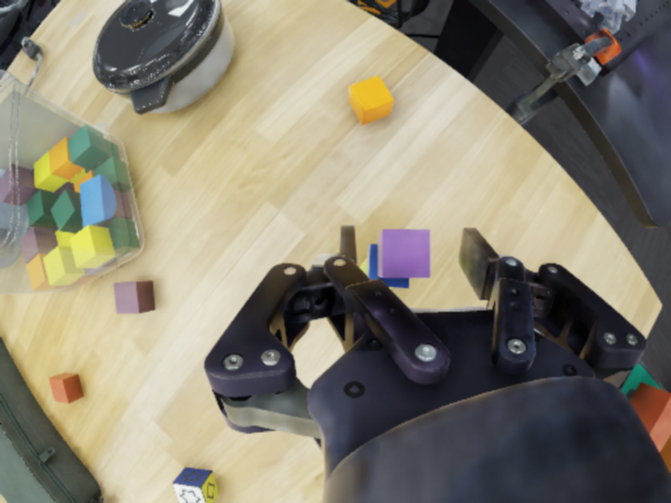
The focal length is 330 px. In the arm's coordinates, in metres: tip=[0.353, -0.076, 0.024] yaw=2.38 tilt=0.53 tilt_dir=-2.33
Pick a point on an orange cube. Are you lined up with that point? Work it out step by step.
Orange cube: pixel (371, 106)
Going straight down, the gripper lands at: (402, 242)
Offset right in the image ~ -0.016 m
Offset up in the image ~ 0.101 m
Image right, in the arm's axes = (cos(yaw), sin(yaw)) = (cos(2.38), sin(2.38)) = (-0.724, 0.690)
Image up, in the arm's axes = (-sin(yaw), cos(yaw)) = (-0.690, -0.724)
Move = offset right * image right + offset up * image up = -0.016 * (-0.724, 0.690) + 0.101 * (-0.690, -0.724) = (-0.058, -0.084) m
New position = tip + move = (0.353, -0.076) + (-0.058, -0.084) = (0.295, -0.160) m
Length of the move = sqrt((-0.058)**2 + (-0.084)**2) = 0.102 m
Lined up (within 0.02 m)? 0.102 >= 0.02, so no
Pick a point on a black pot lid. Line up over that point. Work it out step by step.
Black pot lid: pixel (144, 47)
Going straight down, the gripper lands at: (402, 242)
Offset right in the image ~ -0.183 m
Offset up in the image ~ 0.144 m
Image right, in the arm's axes = (cos(yaw), sin(yaw)) = (cos(2.38), sin(2.38)) = (-0.724, 0.690)
Image up, in the arm's axes = (-sin(yaw), cos(yaw)) = (-0.690, -0.724)
Move = offset right * image right + offset up * image up = -0.183 * (-0.724, 0.690) + 0.144 * (-0.690, -0.724) = (0.033, -0.231) m
New position = tip + move = (0.353, -0.076) + (0.033, -0.231) = (0.386, -0.307) m
Length of the move = sqrt(0.033**2 + (-0.231)**2) = 0.233 m
Already lined up (within 0.02 m)? 0.233 >= 0.02, so no
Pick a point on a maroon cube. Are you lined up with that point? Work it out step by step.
Maroon cube: pixel (142, 298)
Going straight down, the gripper lands at: (402, 242)
Offset right in the image ~ -0.195 m
Offset up in the image ~ -0.043 m
Image right, in the arm's axes = (cos(yaw), sin(yaw)) = (cos(2.38), sin(2.38)) = (-0.724, 0.690)
Image up, in the arm's axes = (-sin(yaw), cos(yaw)) = (-0.690, -0.724)
Move = offset right * image right + offset up * image up = -0.195 * (-0.724, 0.690) + (-0.043) * (-0.690, -0.724) = (0.171, -0.103) m
New position = tip + move = (0.353, -0.076) + (0.171, -0.103) = (0.524, -0.179) m
Length of the move = sqrt(0.171**2 + (-0.103)**2) = 0.200 m
Lined up (within 0.02 m)? 0.200 >= 0.02, so no
